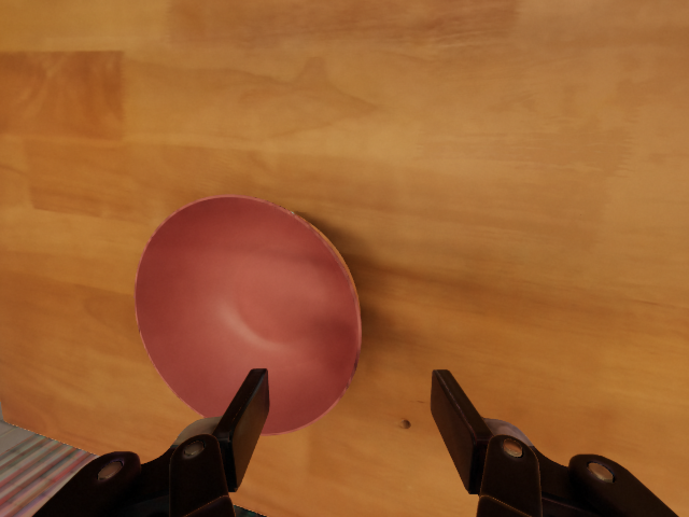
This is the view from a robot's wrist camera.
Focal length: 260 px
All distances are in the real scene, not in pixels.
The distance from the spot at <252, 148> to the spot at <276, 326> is 16 cm.
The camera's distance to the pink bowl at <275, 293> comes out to 24 cm.
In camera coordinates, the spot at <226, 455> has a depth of 8 cm.
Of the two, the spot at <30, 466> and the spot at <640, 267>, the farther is the spot at <30, 466>.
